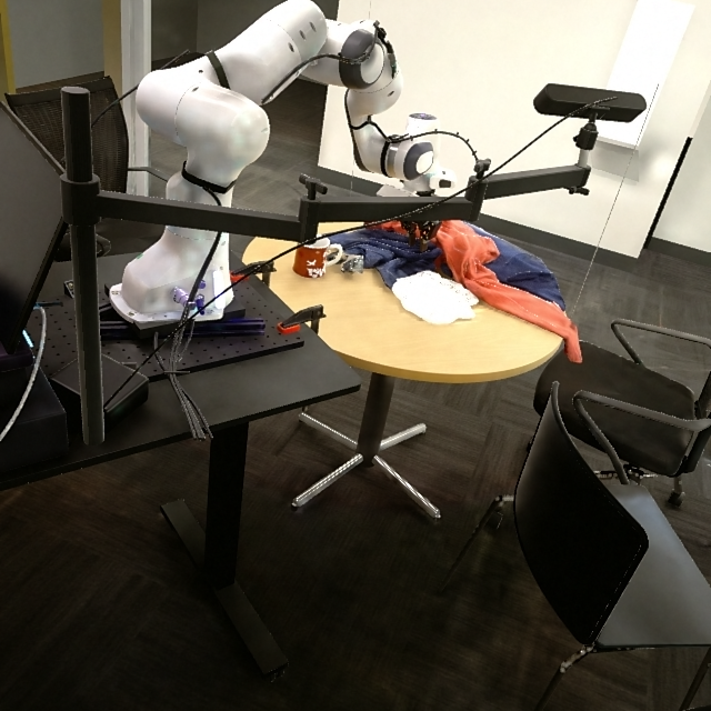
[request] The orange scarf at 471,251: less than 1m from camera?
[reply] no
[request] Determine the distance from the orange scarf at 471,251 to the plain chair at 618,582.
[reply] approx. 1.04m
[request] What is the depth value of the red mug at 316,257?
[reply] approx. 1.87m
[request] Tell me the distance from the camera to point 386,79.
[reply] approx. 1.42m
[request] What's the distance from my viewpoint to the white scalloped paper placemat at 426,283?
[reply] approx. 1.92m
[request] How far is it from the white scalloped paper placemat at 426,283 over to point 314,509?
[reply] approx. 0.78m
[request] Need depth of the plain chair at 618,582 from the camera.
[reply] approx. 1.27m
